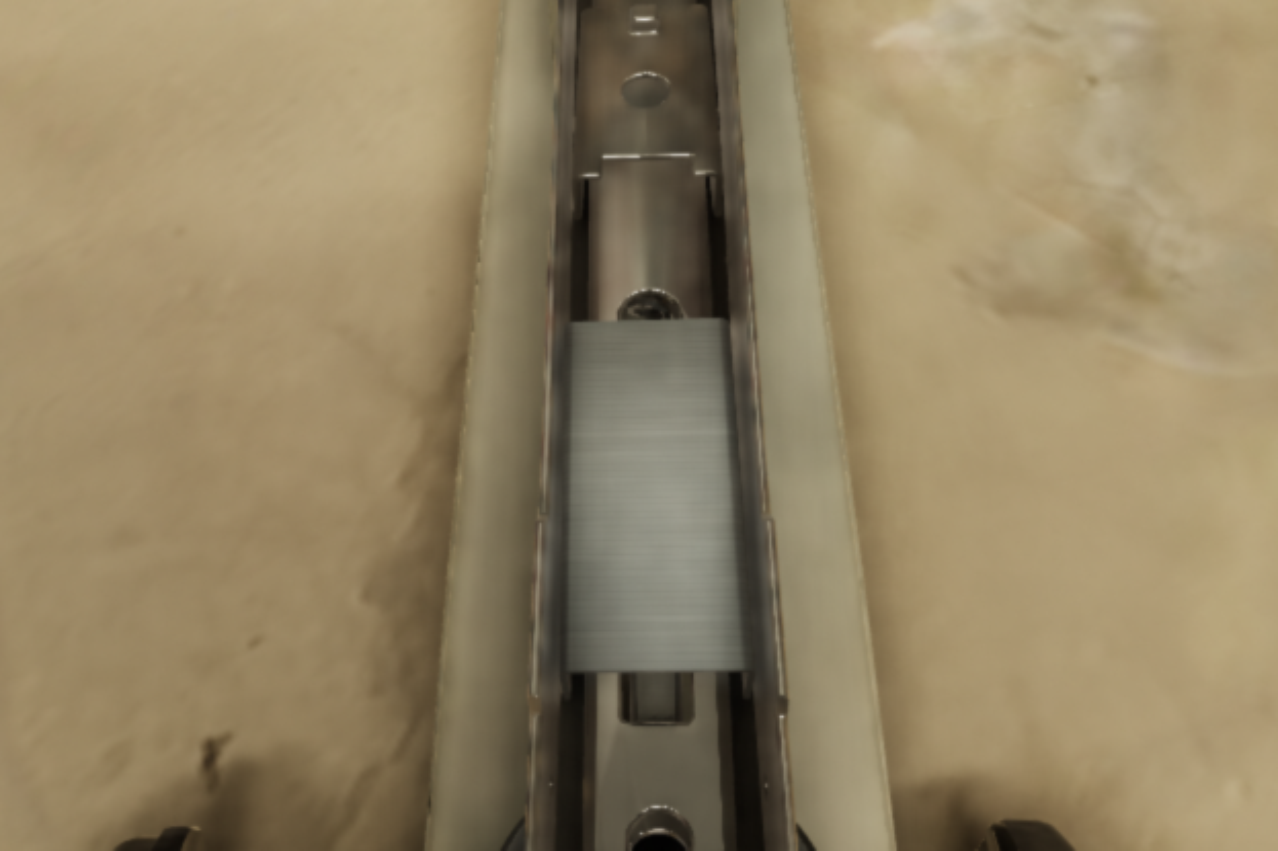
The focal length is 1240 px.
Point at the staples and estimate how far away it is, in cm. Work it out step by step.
Position in the image: (669, 456)
Opposite edges: (562, 508), (742, 508)
Apparent size = 742 − 562 = 180 px
Physical size ≈ 1.3 cm
Depth = focal length × physical size / apparent size = 1240 × 1.3 / 180 = 9.0 cm
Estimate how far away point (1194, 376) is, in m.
0.121
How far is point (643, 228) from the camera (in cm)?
10.1
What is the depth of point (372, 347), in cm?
12.9
